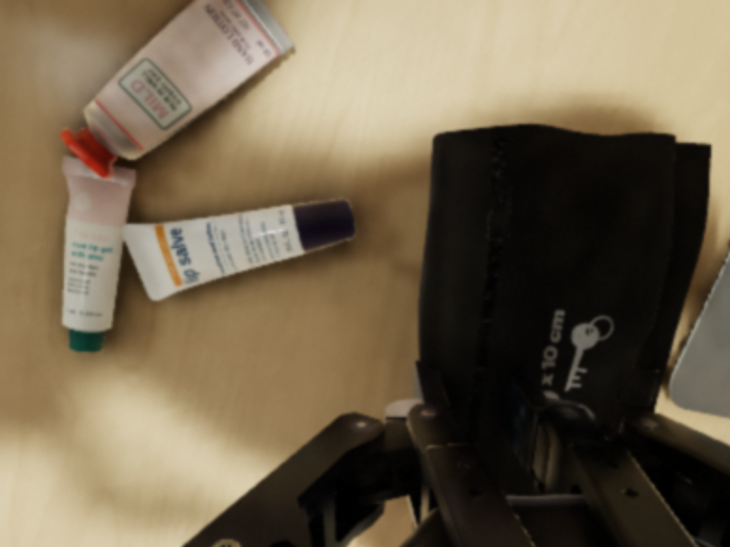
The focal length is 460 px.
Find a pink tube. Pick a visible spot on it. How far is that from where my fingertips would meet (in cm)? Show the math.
Where the fingertips would meet: pixel (466, 385), depth ~ 17.0 cm
Pink tube: pixel (147, 108), depth ~ 15.2 cm
Ahead = object depth - fingertip depth = 15.2 - 17.0 = -1.8 cm
Right of the fingertips ~ -10.8 cm
Down from the fingertips ~ -9.3 cm
Straight-line distance = sqrt(ahead**2 + right**2 + down**2) = sqrt((-1.8)**2 + (-10.8)**2 + (-9.3)**2) = 14.4 cm
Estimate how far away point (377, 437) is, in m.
0.114
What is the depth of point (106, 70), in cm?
15.8
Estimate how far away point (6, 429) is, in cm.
18.9
